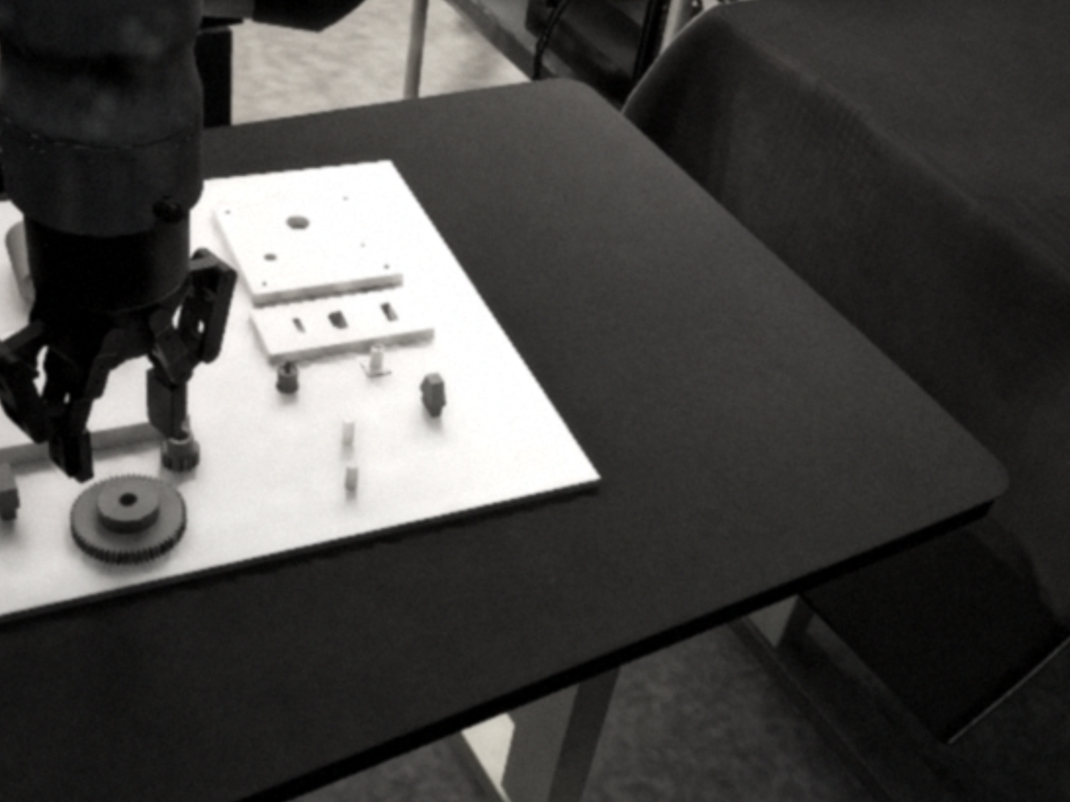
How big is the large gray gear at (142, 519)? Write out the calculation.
Real size ≈ 6.3 cm
Endpoints: (70, 519), (187, 519)
Size in pixels = 187 - 70 = 117 px
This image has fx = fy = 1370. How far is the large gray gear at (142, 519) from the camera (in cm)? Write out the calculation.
Distance from the camera = focal length * real size / size in pixels = 1370 * 6.3 / 117 = 73.8 cm
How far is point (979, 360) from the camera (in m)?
1.284
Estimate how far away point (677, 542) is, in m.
0.848
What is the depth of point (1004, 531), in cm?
131.3
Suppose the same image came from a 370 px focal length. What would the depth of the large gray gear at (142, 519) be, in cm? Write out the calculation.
Distance from the camera = focal length * real size / size in pixels = 370 * 6.3 / 117 = 19.9 cm
